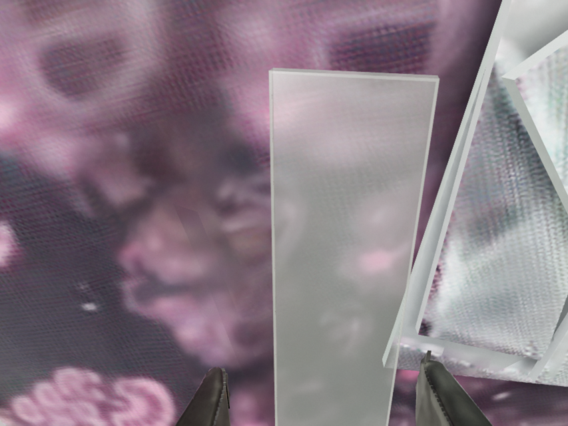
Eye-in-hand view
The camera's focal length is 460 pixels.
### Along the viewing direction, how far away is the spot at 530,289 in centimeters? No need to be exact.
9

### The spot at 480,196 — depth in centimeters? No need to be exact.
8

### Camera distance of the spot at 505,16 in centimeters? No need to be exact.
6

